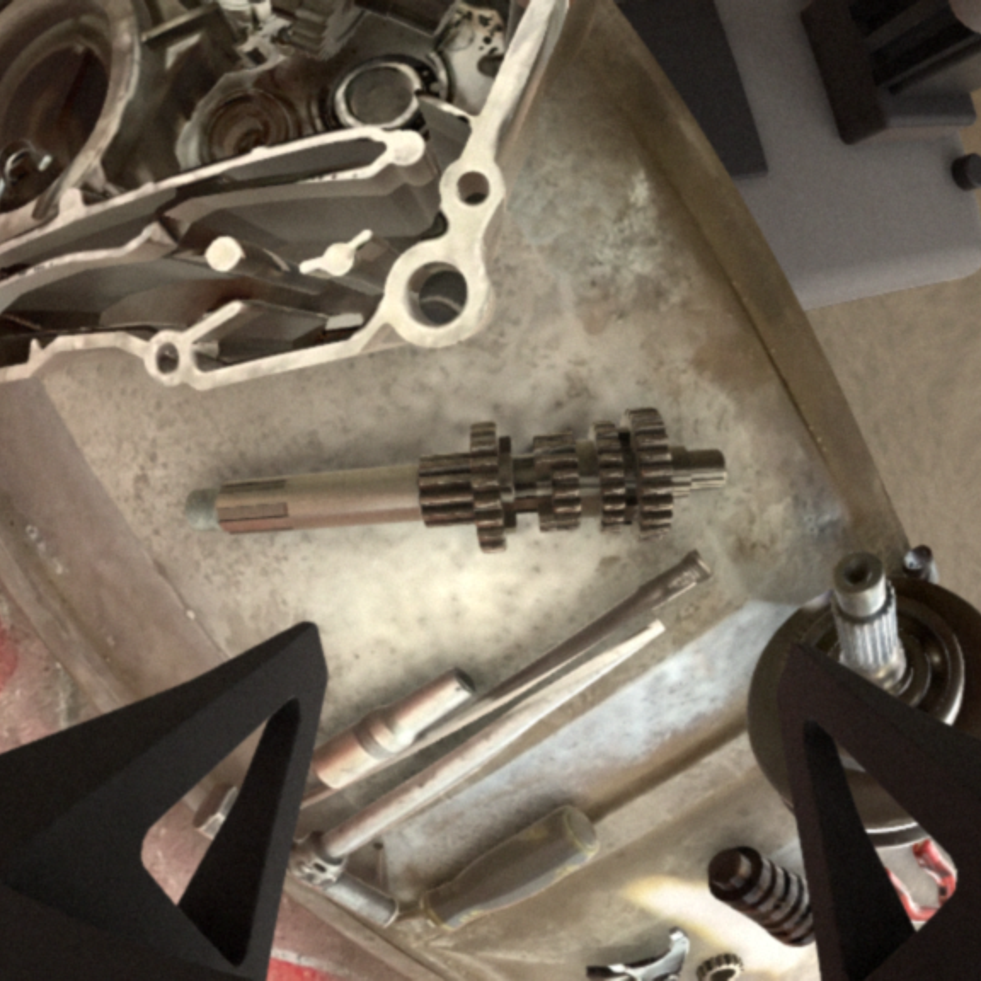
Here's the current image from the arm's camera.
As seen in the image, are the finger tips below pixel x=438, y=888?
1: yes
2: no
2
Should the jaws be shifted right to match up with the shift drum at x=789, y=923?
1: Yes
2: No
1
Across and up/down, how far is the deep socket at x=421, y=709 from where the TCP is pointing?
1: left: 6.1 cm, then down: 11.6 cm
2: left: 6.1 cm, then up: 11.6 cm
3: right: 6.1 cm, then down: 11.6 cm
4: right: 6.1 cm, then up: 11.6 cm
1
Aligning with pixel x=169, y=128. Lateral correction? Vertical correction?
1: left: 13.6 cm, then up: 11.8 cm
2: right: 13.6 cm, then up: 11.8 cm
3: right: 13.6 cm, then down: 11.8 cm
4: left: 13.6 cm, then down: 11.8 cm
1
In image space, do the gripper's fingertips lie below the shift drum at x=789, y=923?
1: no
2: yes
1
